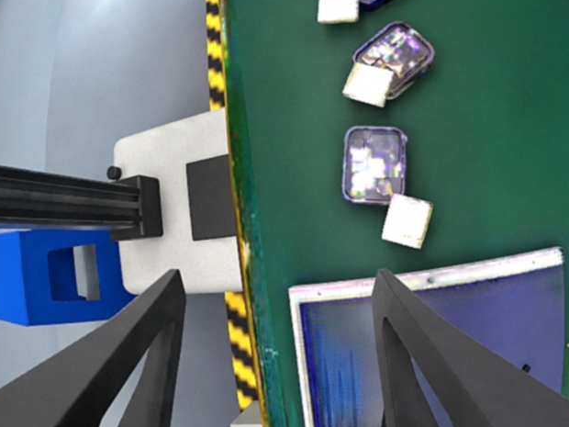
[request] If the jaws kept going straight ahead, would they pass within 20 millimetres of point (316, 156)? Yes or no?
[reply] No
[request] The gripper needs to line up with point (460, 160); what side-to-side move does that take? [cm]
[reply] 11.4 centimetres to the right
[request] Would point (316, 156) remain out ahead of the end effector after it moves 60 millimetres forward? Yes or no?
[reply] Yes
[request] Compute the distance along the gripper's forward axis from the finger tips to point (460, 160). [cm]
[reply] About 11.0 centimetres
